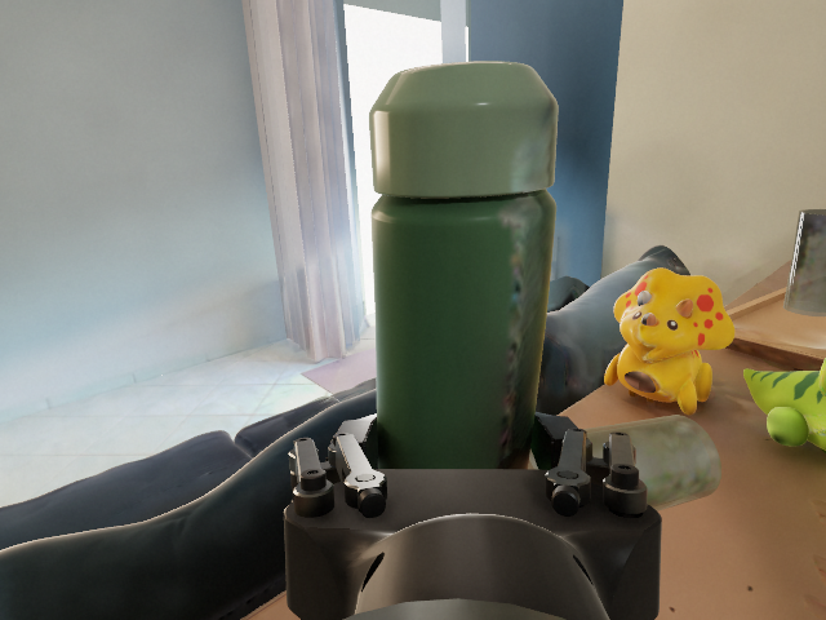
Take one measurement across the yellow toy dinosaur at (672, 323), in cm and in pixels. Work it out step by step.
Actual size ≈ 12.5 cm
Opposite edges: (647, 400), (689, 276)
Size in pixels = √((689 − 647)² + (400 − 276)²) = 131 px
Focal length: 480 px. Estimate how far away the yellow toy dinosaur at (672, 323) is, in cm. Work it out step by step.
Depth = focal length × actual size / size in pixels = 480 × 12.5 / 131 = 45.8 cm
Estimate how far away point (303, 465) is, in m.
0.134
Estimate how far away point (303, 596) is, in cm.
11.3
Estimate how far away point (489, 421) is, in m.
0.173
